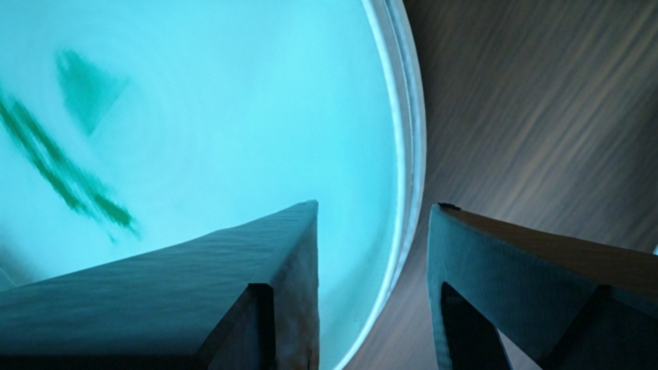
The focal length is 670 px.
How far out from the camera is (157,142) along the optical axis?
0.183m

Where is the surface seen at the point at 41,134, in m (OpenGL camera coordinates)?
(-0.087, 0.015, -0.203)

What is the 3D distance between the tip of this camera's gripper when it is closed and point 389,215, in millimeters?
43

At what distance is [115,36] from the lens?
17.5cm

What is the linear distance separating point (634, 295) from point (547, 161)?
0.378 feet

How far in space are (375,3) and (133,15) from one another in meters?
0.075

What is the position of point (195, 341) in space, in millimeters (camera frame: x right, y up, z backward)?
(-6, -8, -32)

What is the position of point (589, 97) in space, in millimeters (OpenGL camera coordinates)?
(56, 19, -146)

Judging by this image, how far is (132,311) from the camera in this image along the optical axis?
3.8 cm

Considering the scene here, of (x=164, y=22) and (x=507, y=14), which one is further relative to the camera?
(x=164, y=22)

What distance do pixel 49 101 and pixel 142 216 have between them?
0.043 meters

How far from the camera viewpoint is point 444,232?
96 mm

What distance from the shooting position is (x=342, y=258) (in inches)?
6.63

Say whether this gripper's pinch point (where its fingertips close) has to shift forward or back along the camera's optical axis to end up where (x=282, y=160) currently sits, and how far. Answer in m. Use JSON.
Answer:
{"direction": "forward", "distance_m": 0.059}

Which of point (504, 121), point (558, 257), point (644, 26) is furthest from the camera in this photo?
point (504, 121)

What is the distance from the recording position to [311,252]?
0.083 m

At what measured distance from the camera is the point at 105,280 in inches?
1.86

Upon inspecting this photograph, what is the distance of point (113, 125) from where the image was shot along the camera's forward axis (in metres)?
0.188

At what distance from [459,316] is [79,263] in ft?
0.518

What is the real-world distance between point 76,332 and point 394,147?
113 mm

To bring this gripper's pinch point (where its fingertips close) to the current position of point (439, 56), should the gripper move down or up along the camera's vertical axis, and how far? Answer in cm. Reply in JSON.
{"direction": "up", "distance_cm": 4.0}

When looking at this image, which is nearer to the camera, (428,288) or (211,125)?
(428,288)

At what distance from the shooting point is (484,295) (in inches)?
2.99

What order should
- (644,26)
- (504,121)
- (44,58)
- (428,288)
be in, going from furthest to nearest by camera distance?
(44,58) → (504,121) → (644,26) → (428,288)

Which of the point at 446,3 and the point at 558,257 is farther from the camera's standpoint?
the point at 446,3

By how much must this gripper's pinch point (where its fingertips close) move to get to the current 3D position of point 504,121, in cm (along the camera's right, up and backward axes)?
(3.3, 2.5, -4.8)

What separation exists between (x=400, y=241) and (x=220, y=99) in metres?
0.061
